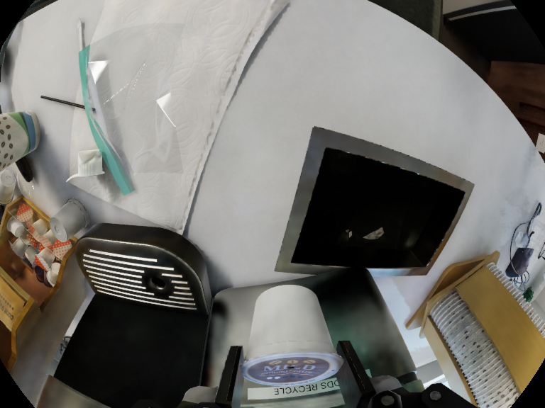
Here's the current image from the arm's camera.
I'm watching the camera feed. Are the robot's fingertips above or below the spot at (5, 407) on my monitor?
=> above
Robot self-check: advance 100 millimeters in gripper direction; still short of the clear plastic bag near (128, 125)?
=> no
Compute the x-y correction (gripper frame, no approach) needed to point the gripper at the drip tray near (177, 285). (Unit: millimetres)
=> left: 120 and down: 28
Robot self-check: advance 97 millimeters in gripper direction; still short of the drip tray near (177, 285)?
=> yes
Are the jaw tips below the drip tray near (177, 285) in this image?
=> yes
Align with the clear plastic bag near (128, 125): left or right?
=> left
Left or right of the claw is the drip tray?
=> left
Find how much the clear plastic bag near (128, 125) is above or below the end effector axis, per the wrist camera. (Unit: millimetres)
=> up: 139
